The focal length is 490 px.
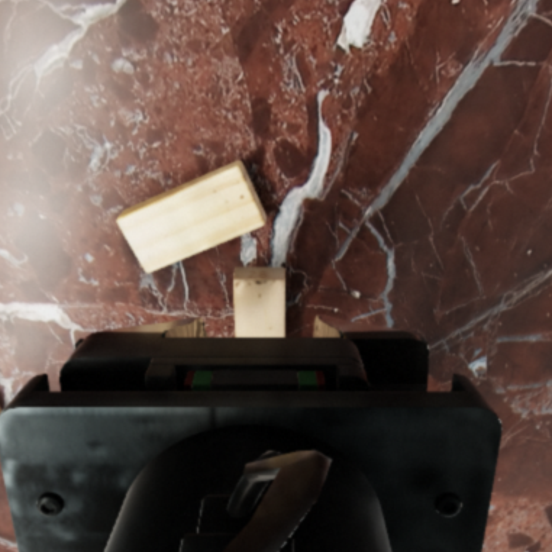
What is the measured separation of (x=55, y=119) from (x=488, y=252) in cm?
20.6

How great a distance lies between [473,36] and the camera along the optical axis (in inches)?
7.75

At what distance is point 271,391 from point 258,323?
0.131 m

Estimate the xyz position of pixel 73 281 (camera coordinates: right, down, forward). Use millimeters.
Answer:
(-100, 2, 240)

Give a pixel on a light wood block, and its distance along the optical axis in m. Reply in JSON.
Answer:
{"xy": [155, 244], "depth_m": 0.217}

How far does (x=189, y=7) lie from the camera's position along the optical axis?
19.2 centimetres

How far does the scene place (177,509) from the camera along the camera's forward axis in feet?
0.268

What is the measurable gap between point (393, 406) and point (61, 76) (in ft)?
0.617

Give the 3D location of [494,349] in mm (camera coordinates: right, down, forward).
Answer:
(113, 38, 258)

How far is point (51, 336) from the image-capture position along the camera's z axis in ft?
0.831

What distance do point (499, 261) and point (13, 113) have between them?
23.1 cm

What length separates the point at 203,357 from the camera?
0.114 meters

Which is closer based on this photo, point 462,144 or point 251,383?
point 251,383

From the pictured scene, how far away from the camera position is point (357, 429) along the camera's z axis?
10.0 cm

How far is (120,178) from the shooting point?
0.220 m

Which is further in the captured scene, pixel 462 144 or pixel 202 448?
pixel 462 144

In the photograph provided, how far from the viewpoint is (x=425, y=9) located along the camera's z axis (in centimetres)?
19.3
